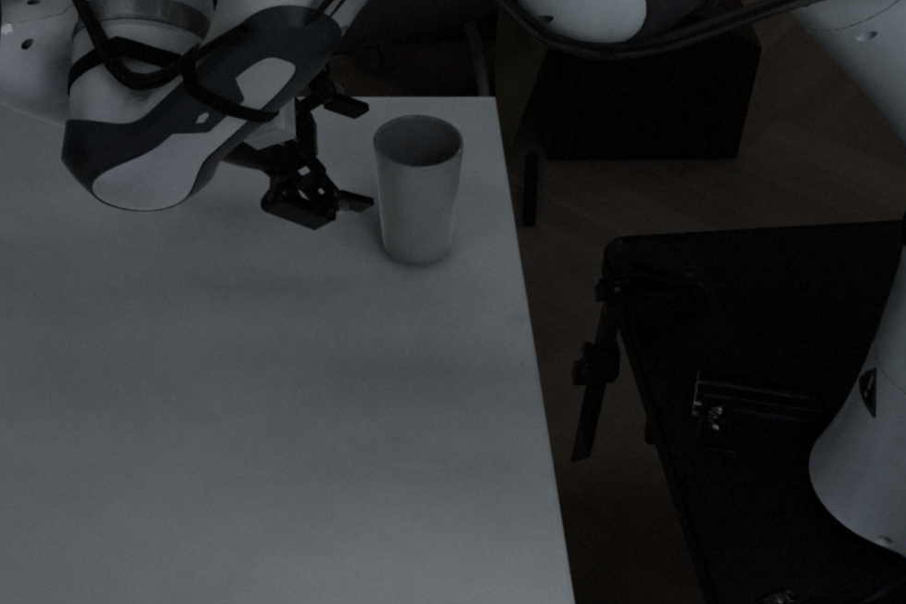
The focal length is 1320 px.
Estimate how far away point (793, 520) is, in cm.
106.9
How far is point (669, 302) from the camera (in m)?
1.242
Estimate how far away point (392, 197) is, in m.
1.251
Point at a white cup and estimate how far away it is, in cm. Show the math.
Location: (409, 191)
Endpoints: (418, 115), (418, 263)
Size in the image = 263 − 115 = 148 px
Real size ≈ 14.5 cm
Depth = focal length × real size ÷ size in the image = 1320 × 14.5 ÷ 148 = 129.3 cm
